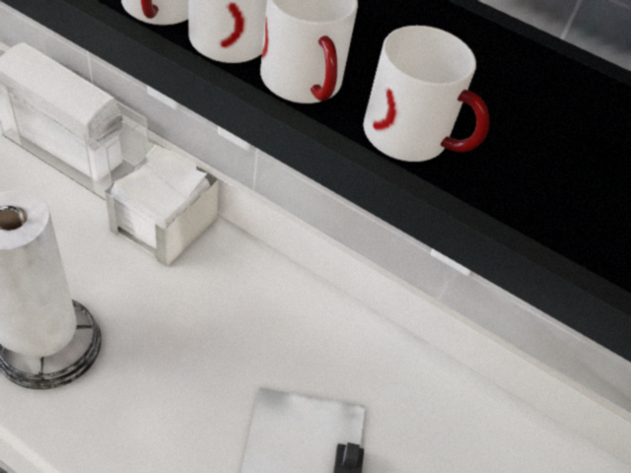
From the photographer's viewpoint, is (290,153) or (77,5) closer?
(290,153)

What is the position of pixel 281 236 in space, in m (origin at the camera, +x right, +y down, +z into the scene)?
(-0.065, 0.001, 1.375)

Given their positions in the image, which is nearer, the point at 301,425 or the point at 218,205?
the point at 301,425

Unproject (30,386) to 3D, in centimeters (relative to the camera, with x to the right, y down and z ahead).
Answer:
(-46.0, 24.2, 116.7)

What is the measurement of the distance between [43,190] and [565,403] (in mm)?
1048

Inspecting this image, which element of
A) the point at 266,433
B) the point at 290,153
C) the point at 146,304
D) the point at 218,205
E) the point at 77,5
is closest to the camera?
the point at 290,153

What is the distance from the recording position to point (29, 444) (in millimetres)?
1115

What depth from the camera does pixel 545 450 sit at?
122.1cm

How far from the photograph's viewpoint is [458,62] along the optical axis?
2.147 feet

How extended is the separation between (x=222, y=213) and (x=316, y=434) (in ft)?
1.599

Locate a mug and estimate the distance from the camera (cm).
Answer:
(414,125), 63.7 cm

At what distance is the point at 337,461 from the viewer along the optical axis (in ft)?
3.743

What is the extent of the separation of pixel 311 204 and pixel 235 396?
0.357m

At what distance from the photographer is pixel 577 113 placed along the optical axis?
29.75 inches

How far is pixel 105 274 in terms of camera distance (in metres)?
1.327

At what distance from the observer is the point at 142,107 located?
1.394 meters

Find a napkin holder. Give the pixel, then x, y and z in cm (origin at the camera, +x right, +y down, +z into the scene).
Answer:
[169, 236], at (-26.2, -0.1, 129.6)

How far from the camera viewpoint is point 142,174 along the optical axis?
4.343 feet

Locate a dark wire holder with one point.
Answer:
[4,366]

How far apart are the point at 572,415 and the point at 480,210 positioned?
2.358 ft
